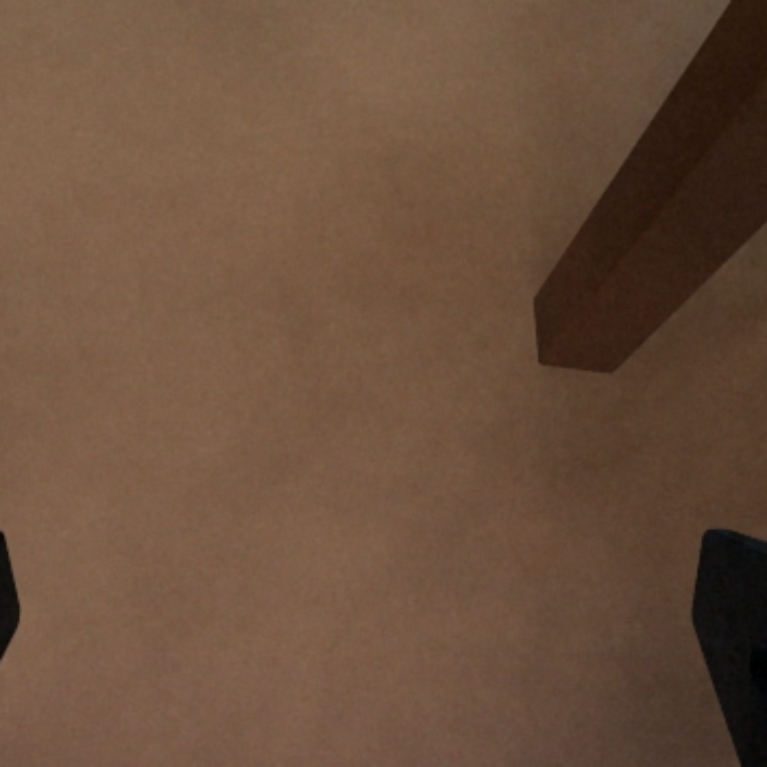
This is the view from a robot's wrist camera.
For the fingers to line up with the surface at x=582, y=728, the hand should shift 10 cm right.
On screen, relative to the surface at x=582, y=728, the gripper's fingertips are higher.
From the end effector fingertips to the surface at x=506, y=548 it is 35 cm.
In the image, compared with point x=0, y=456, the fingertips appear lower.
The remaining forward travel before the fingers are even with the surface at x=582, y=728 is 22 cm.
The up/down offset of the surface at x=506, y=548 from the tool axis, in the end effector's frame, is 19 cm down.
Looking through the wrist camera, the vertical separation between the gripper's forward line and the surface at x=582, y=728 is 26 cm down.
